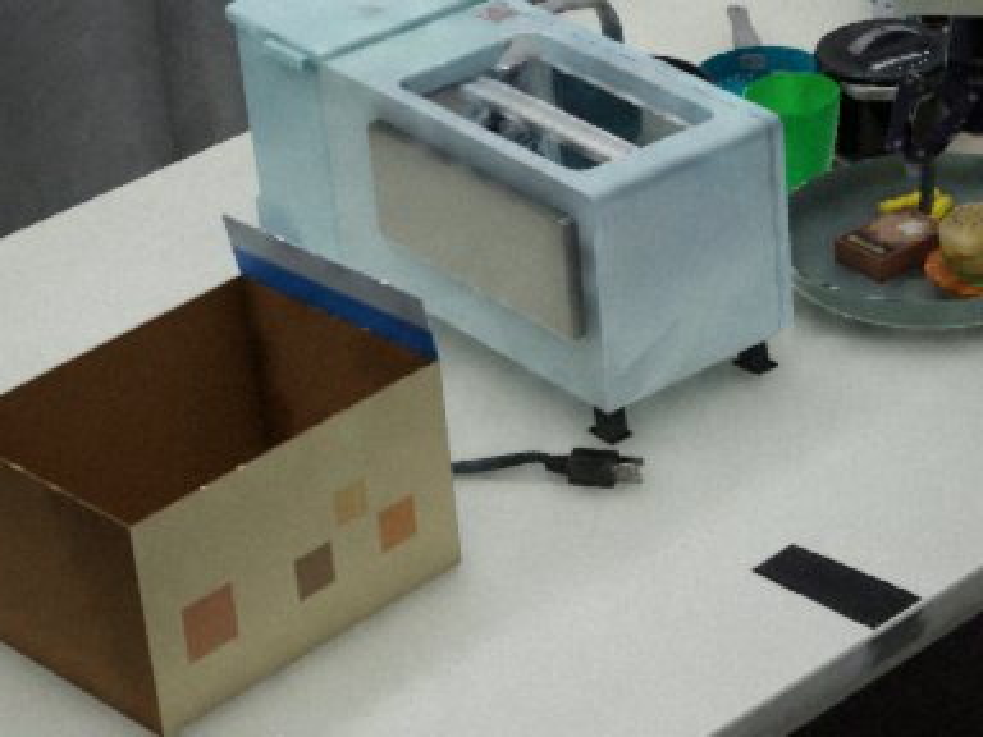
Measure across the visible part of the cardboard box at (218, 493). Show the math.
True span ≈ 25.8 cm
Opposite edges: (122, 332), (312, 650)
Apparent span = √((312 − 122)² + (650 − 332)²) = 370 px
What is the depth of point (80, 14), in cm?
331.9
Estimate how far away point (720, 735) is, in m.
2.11
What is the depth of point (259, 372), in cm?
237.0
